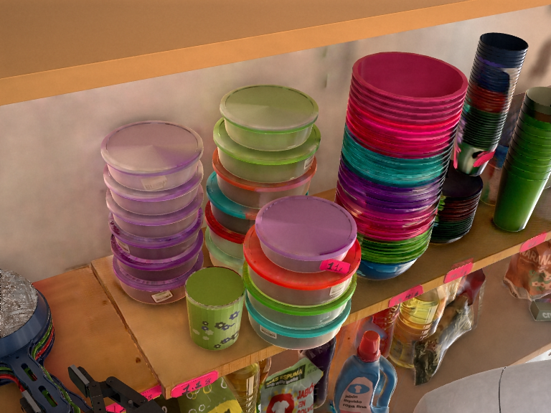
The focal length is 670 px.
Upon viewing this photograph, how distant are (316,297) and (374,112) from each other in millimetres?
243

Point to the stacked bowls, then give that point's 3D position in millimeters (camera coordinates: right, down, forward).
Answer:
(387, 193), at (149, -17, 891)

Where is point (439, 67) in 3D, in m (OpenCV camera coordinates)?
(0.223, -0.189, 0.911)

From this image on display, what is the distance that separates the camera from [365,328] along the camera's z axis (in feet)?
4.423

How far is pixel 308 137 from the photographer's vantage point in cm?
92.3

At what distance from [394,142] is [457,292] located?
68.3 cm

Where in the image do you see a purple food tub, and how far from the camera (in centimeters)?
[128, 180], 83.7 centimeters

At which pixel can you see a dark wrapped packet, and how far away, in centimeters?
(429,359), 133.3 centimeters

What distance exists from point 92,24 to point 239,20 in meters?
0.142

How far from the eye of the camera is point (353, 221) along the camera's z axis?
0.860 meters

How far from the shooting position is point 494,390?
447mm

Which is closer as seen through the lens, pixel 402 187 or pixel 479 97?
pixel 402 187

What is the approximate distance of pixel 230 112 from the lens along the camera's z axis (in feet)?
2.894

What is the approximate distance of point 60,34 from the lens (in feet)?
2.001

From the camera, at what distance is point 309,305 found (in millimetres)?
835

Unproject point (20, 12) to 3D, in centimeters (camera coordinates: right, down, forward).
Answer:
(-24.7, -18.8, 64.9)

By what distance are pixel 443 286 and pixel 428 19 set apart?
735mm

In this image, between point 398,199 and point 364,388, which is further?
point 364,388

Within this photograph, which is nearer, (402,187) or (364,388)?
(402,187)

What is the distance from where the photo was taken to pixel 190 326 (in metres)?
0.884

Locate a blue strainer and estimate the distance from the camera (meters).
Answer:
(15, 342), 0.815 meters
